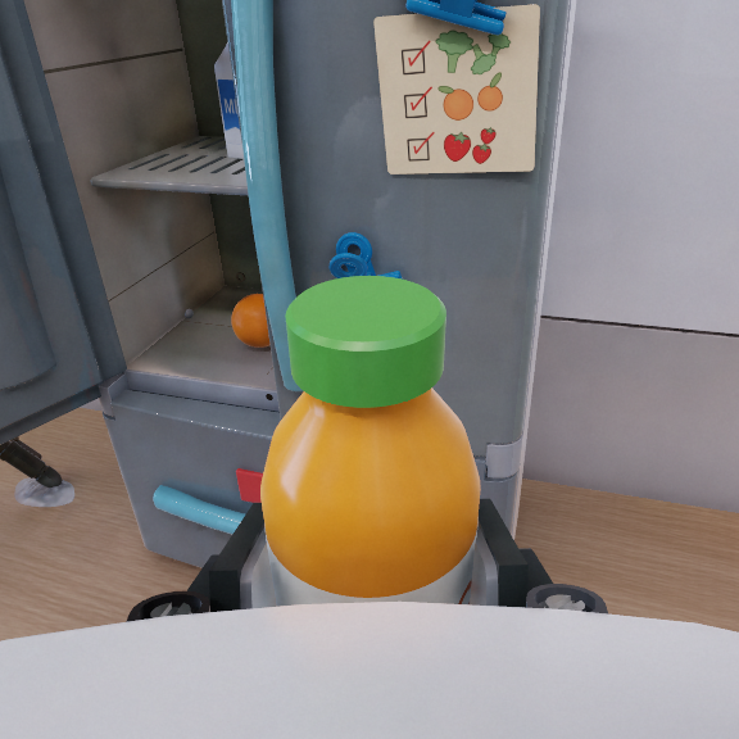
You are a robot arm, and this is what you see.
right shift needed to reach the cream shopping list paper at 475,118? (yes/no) yes
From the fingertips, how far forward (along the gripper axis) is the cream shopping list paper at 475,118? Roughly 21.3 centimeters ahead of the tips.
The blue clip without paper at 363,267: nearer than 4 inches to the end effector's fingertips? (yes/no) no
